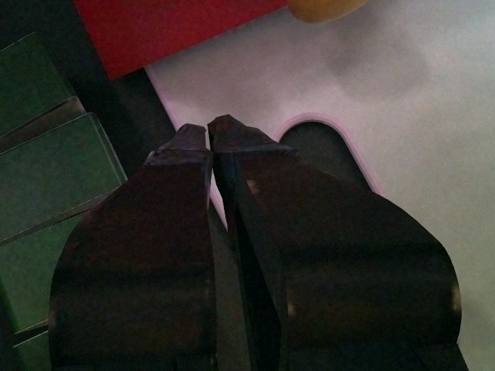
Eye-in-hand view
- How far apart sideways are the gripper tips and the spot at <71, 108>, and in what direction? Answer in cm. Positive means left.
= +3
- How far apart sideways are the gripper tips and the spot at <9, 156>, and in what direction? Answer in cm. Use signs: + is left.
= +5
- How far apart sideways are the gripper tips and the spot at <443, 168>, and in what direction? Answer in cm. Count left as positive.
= -7
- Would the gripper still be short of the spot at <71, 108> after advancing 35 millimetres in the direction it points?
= no
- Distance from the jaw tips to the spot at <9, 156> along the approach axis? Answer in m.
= 0.01
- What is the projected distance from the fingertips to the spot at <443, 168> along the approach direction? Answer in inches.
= 1
